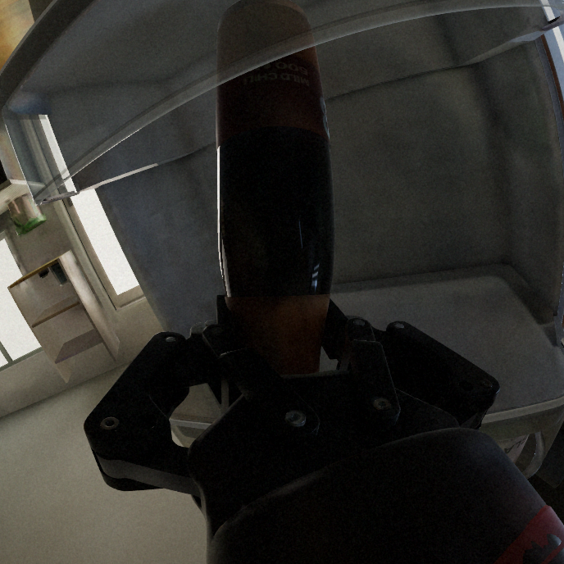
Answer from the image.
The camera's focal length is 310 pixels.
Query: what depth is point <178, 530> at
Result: 0.891 meters
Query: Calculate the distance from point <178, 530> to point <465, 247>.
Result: 1.309 meters
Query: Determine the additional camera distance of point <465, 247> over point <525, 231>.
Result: 0.065 meters
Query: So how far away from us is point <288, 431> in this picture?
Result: 0.069 meters
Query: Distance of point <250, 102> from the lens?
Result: 0.125 meters
